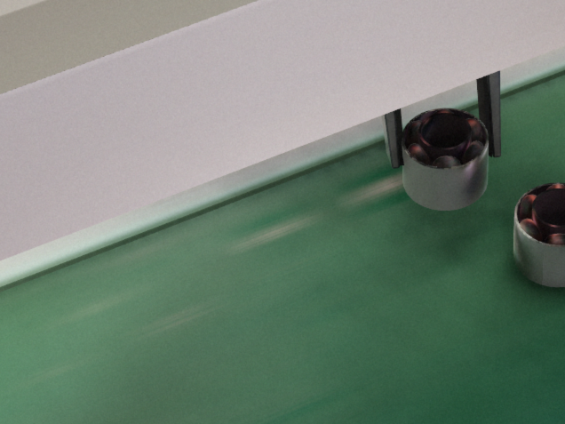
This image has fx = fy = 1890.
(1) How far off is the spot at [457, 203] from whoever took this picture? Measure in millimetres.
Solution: around 991 mm
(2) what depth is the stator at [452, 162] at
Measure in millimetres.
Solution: around 973 mm
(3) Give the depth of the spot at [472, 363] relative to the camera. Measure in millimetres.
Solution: around 955 mm
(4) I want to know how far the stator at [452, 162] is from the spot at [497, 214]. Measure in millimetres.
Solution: around 63 mm
